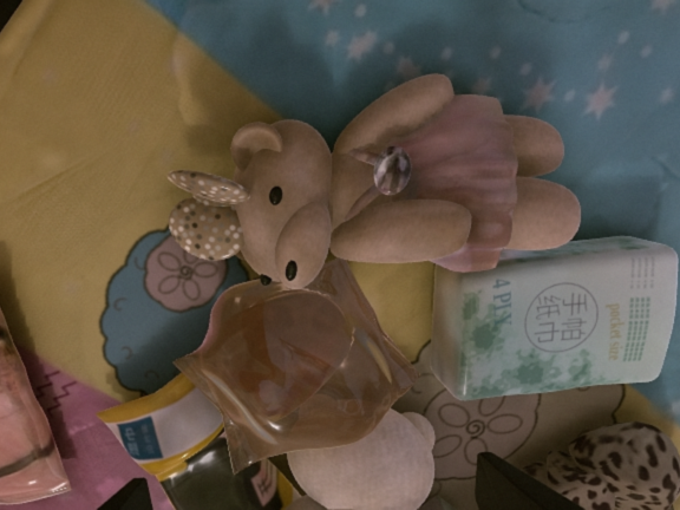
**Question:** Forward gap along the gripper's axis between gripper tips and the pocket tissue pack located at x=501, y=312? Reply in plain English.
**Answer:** Around 50 mm to go.

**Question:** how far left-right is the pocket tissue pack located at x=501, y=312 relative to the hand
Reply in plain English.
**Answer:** 67 mm to the right, roughly.

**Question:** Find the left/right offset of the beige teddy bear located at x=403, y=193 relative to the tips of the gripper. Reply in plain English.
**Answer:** Estimate: 30 mm to the right.

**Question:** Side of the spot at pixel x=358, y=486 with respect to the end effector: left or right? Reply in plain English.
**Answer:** Right.

